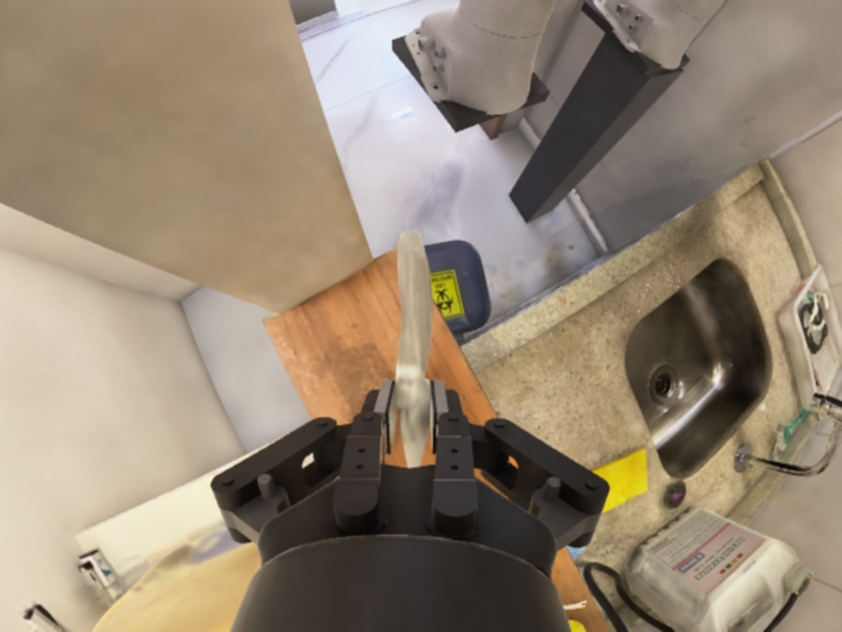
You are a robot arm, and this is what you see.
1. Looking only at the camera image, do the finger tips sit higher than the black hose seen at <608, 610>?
Yes.
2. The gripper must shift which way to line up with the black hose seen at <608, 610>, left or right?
Pretty sure it's right.
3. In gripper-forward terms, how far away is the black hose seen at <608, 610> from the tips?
Estimated 4.4 centimeters.
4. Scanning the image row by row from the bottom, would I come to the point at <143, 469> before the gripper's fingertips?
Yes.
